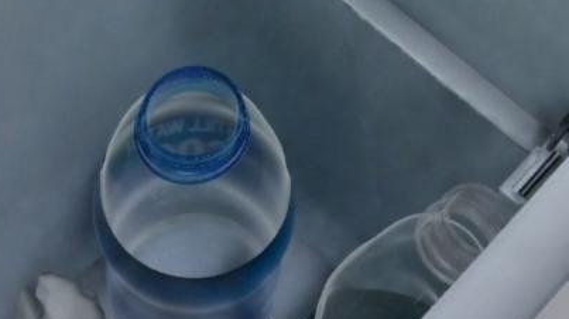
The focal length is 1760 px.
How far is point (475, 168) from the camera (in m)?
0.601
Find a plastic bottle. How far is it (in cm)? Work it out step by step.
Position in the image: (189, 211)
Edge pixels: (93, 200), (287, 246)
Size in the image = √((287 - 93)² + (246 - 200)²) = 199 px
True size ≈ 7.1 cm
Distance from the camera = focal length · true size / size in the image = 1760 · 7.1 / 199 = 62.8 cm
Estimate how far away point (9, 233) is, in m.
0.651
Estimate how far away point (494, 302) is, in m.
0.413
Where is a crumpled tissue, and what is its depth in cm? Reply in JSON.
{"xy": [78, 314], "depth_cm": 70.1}
